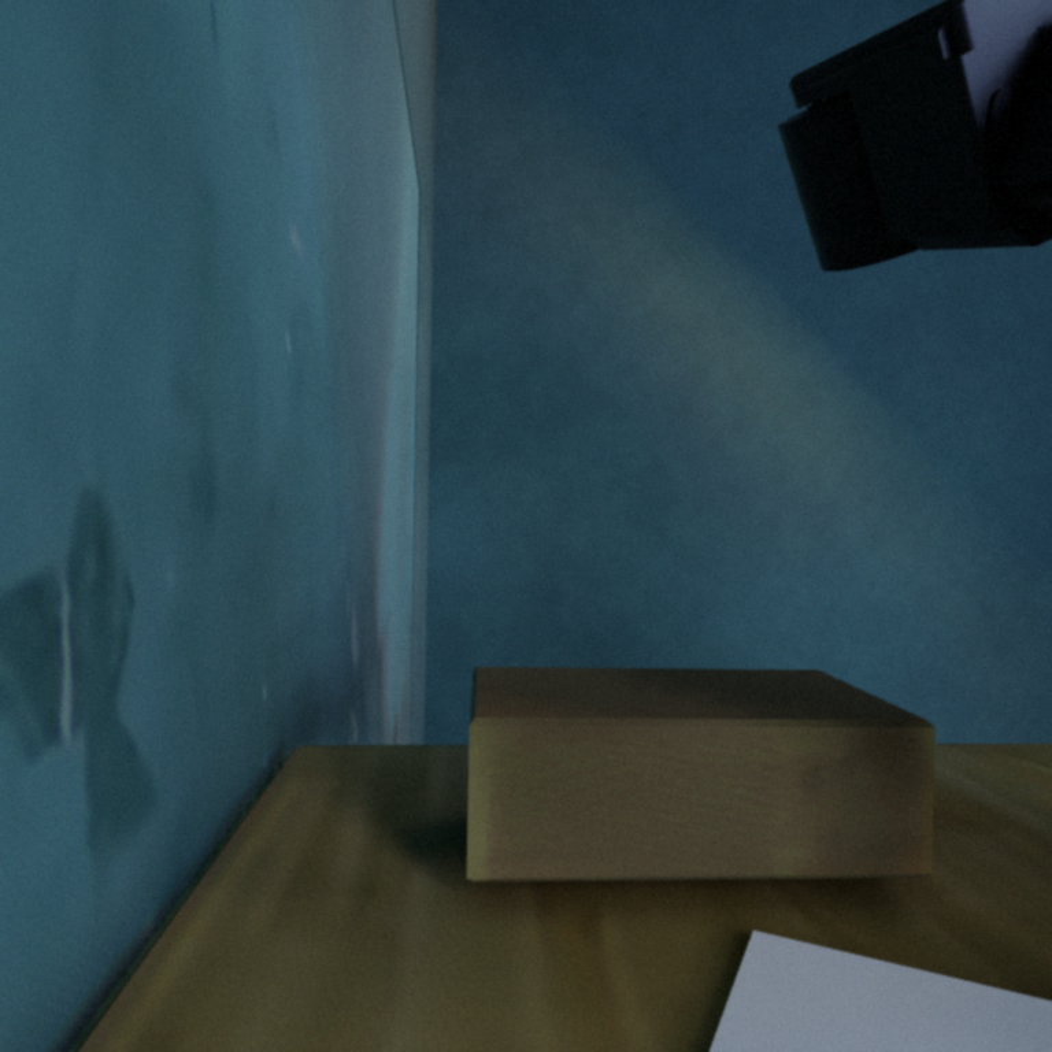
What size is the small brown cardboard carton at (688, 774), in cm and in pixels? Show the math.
Physical span ~ 14.8 cm
Edges: (468, 774), (933, 774)
Span in pixels = 933 - 468 = 465 px
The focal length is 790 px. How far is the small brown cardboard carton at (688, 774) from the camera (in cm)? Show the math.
Distance = focal length * physical span / span in pixels = 790 * 14.8 / 465 = 25.1 cm
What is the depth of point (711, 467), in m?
1.968
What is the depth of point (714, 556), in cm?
197.2
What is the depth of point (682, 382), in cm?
196.0
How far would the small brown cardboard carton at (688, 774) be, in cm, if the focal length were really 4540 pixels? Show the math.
Distance = focal length * physical span / span in pixels = 4540 * 14.8 / 465 = 144.5 cm
